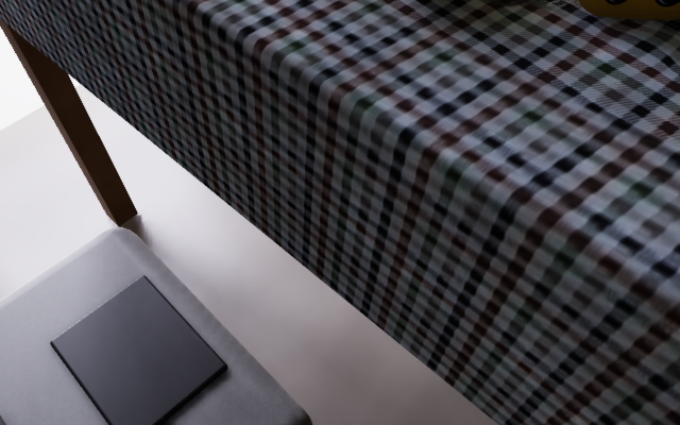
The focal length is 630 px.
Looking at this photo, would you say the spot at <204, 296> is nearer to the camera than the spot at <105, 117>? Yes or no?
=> yes
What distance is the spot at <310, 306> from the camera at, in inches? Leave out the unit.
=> 42.6
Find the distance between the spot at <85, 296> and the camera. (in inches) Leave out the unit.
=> 34.9
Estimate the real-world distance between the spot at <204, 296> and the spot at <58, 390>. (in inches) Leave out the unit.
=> 13.3
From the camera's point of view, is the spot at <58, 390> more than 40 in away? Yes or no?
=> no
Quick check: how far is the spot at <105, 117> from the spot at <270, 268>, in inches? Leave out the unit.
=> 22.9
